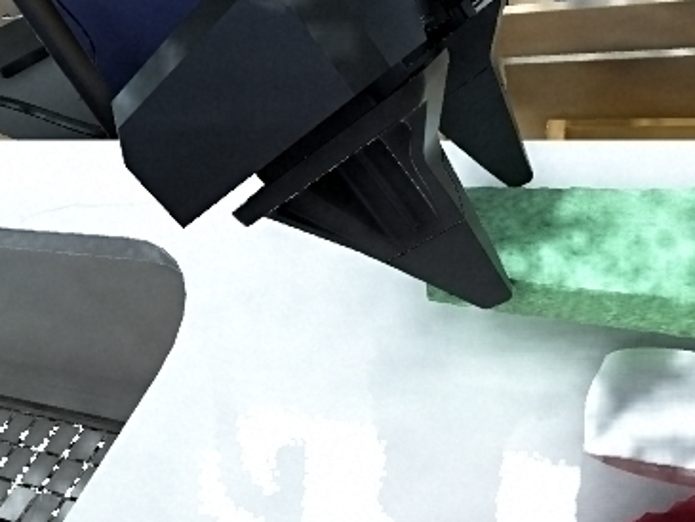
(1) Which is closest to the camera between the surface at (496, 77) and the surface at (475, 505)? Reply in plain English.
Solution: the surface at (475, 505)
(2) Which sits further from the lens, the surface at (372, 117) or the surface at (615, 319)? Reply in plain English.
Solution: The surface at (615, 319) is further away.
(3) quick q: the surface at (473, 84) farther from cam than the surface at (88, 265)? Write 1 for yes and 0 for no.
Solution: 0
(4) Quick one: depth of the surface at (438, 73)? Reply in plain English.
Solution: It's about 10.9 centimetres away.
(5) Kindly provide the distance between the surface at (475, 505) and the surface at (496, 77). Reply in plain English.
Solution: Estimated: 15.9 centimetres.
